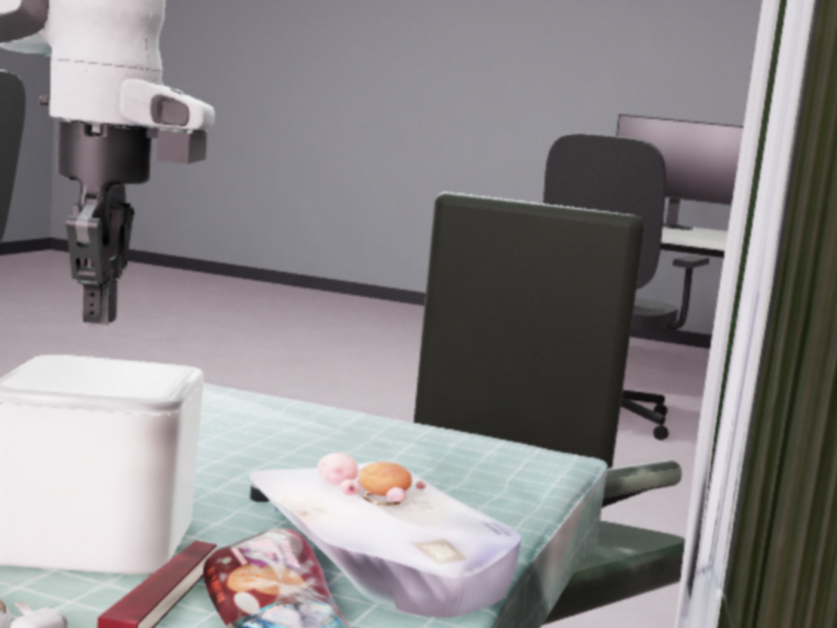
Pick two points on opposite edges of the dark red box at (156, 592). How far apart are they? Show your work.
True size ≈ 3.1 cm
Opposite edges: (146, 579), (171, 610)
Size in the image = √((171 - 146)² + (610 - 579)²) = 40 px
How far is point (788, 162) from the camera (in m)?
1.321
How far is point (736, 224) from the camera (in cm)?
159.0
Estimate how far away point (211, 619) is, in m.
0.820
